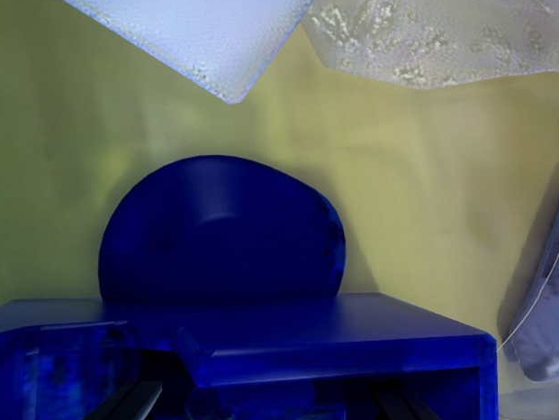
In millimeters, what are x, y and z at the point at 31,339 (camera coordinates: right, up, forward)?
(-88, -46, 123)

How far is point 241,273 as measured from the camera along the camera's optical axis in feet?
0.561

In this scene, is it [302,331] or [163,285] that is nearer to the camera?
[302,331]

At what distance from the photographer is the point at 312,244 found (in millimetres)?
190

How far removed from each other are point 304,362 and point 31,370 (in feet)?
0.320

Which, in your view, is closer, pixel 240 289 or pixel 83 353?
pixel 83 353

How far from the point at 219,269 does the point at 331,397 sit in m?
0.074

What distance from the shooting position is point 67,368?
5.01 inches

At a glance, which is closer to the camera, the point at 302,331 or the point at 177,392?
the point at 302,331

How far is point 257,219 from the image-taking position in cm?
17.7

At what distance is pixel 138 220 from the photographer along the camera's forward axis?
171 millimetres

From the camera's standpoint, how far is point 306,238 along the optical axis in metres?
0.188

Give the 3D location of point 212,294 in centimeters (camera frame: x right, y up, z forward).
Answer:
(-3.2, -4.0, 16.6)

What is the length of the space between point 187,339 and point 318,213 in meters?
0.105

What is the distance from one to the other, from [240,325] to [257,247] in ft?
0.166

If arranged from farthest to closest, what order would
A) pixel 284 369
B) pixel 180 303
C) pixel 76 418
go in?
pixel 180 303, pixel 76 418, pixel 284 369

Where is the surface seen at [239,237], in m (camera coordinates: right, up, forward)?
(-0.020, -0.014, 0.173)

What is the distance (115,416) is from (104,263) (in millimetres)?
84

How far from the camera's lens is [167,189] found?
177 millimetres

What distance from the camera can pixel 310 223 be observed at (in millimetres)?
192

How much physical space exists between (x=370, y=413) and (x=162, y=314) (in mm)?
115

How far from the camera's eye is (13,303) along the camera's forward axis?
0.538 ft

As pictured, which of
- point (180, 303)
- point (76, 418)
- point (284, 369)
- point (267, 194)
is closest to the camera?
point (284, 369)
